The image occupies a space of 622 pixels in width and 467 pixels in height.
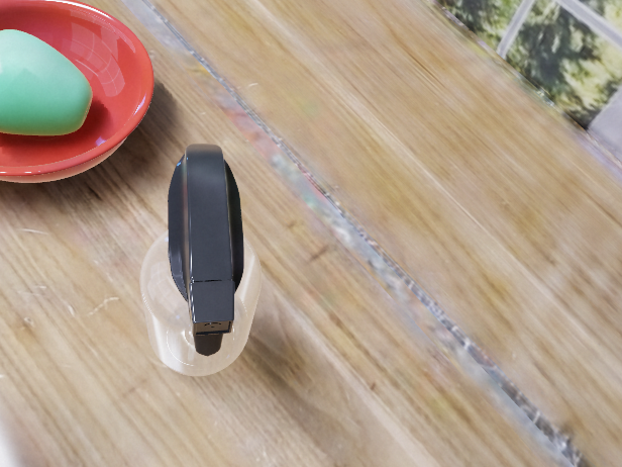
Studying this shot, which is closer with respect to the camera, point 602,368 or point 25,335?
point 25,335

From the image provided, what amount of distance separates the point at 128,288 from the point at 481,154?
0.319m

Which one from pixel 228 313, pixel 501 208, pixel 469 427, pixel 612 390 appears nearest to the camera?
pixel 228 313

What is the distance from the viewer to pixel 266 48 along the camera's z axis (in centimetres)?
51.0

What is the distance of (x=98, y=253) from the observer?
387mm

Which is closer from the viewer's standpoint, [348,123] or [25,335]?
[25,335]

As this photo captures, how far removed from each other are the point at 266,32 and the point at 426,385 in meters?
0.344

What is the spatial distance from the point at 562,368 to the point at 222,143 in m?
0.313

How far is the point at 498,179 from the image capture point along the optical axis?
486 mm

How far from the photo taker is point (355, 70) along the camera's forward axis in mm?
518

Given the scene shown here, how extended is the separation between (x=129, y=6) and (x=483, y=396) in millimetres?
441

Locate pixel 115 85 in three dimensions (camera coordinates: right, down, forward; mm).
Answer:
(-151, -115, 434)

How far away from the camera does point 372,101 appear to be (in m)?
0.503

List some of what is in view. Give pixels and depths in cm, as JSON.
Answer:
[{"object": "green apple", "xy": [8, 69], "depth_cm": 35.5}]

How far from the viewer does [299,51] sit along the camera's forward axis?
1.693ft

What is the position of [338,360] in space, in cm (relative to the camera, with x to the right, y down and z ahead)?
(1.9, 8.6, 38.2)

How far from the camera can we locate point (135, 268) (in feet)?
1.268

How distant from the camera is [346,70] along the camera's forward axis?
1.692 feet
